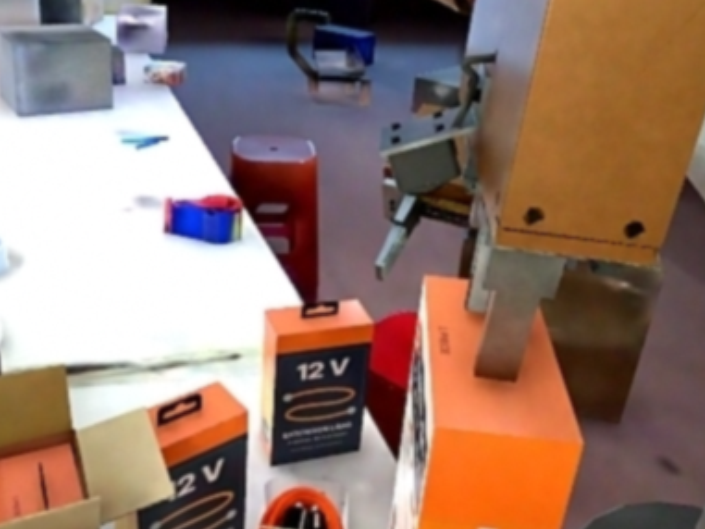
Need depth of pixel (x=546, y=370) from the camera. (Unit: inches) -> 12 in
Which one is more in the foreground, the grey box at (x=78, y=52) or the orange product box at (x=330, y=365)? -> the orange product box
Give the depth of pixel (x=352, y=357) relative to the camera. (Unit: inches) -> 33 in
Depth estimate for pixel (x=674, y=23), please. (Unit: inches) -> 7 in
what depth is pixel (x=622, y=184) at
(Unit: inches) -> 8 in
what depth is pixel (x=65, y=200) at
(Unit: inches) -> 57 in
